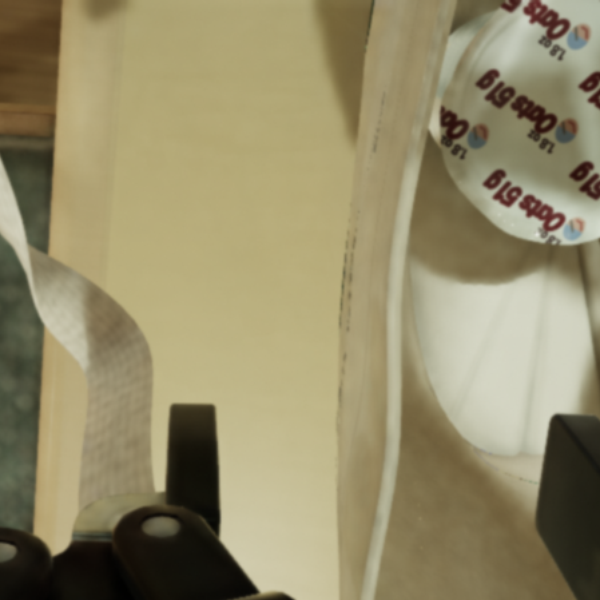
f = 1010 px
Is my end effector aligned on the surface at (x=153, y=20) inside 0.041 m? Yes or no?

no

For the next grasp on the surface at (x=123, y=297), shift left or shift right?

left

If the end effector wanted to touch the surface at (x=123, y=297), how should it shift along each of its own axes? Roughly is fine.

left: 0.07 m; down: 0.07 m; forward: 0.31 m

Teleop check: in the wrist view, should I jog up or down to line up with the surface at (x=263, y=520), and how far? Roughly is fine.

down: 0.19 m

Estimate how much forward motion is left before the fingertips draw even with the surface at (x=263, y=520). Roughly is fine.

approx. 0.31 m

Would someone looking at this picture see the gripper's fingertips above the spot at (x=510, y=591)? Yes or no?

yes

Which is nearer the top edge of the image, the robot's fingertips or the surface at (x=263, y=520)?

the robot's fingertips

